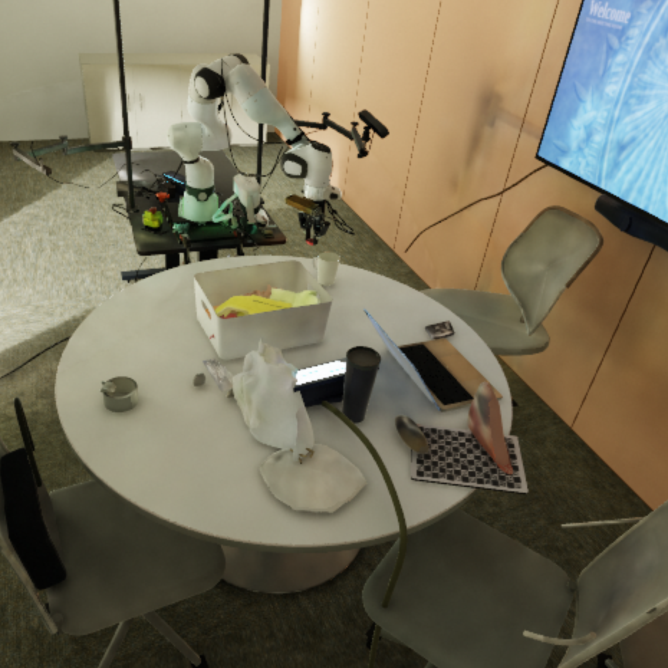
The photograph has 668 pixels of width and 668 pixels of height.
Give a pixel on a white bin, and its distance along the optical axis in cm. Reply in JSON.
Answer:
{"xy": [315, 322], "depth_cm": 193.7}

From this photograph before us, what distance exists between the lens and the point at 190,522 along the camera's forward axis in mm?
1366

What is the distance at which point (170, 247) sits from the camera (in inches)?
94.16

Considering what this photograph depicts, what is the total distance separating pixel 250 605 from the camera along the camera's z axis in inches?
78.17

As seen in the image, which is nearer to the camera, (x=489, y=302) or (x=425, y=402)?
(x=425, y=402)

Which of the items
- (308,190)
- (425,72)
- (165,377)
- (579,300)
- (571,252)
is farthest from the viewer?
(425,72)

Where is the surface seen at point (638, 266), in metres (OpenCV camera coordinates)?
(1.169, -0.263, 2.480)

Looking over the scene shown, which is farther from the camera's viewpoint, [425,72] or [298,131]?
[425,72]

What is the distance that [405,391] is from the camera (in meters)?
1.85

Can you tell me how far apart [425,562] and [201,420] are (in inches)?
28.28

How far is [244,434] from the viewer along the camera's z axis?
63.67 inches

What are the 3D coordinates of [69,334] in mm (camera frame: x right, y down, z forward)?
(-1377, -3, 3064)

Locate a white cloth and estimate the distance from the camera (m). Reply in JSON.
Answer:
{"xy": [272, 394], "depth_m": 1.606}

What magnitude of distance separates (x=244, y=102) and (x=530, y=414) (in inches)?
76.00

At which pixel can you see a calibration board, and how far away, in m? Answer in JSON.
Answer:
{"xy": [443, 458], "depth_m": 1.627}

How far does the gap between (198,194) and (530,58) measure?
5.366 feet

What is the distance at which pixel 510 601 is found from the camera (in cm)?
161.3

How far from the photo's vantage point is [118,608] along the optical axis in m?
1.45

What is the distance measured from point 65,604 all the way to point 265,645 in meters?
0.70

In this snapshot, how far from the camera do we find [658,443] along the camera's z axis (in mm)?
2501
